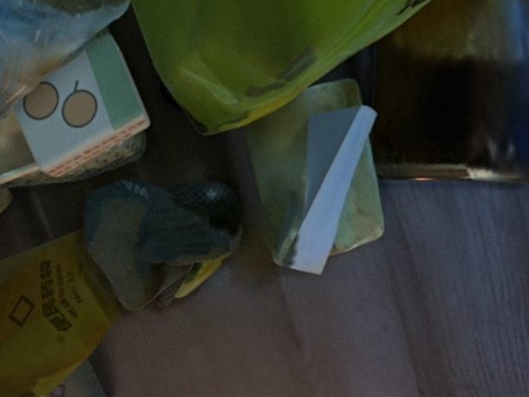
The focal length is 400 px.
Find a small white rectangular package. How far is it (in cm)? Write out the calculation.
Location: (87, 87)
Endpoints: (24, 137), (131, 77)
Span in the image = √((131 - 24)² + (137 - 77)²) = 123 px
Actual span ≈ 6.3 cm
Depth = focal length · actual span / span in the image = 400 · 6.3 / 123 = 20.5 cm
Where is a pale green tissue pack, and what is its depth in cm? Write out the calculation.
Location: (299, 168)
Endpoints: (259, 192), (374, 167)
Span in the image = √((374 - 259)² + (192 - 167)²) = 118 px
Actual span ≈ 9.0 cm
Depth = focal length · actual span / span in the image = 400 · 9.0 / 118 = 30.5 cm
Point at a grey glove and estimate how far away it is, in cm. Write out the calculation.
Location: (126, 230)
Endpoints: (116, 181), (178, 278)
Span in the image = √((178 - 116)² + (278 - 181)²) = 115 px
Actual span ≈ 8.7 cm
Depth = focal length · actual span / span in the image = 400 · 8.7 / 115 = 30.3 cm
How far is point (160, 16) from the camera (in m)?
0.210
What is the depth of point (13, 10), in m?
0.175
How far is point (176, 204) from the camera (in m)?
0.294
